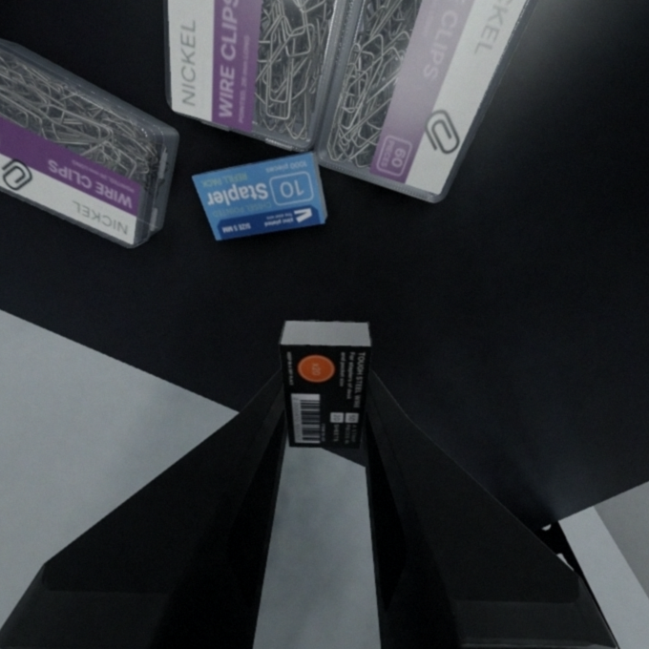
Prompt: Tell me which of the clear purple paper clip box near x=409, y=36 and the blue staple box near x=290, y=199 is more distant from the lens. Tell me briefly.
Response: Probably the blue staple box.

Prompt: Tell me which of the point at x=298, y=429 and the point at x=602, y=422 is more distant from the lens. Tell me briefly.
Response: Probably the point at x=602, y=422.

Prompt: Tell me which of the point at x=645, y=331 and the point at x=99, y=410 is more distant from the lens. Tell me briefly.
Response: Probably the point at x=99, y=410.

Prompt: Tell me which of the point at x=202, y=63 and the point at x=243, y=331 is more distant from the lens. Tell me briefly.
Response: Probably the point at x=243, y=331.

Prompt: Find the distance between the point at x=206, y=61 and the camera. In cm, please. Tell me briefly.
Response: It's roughly 9.1 cm from the lens.

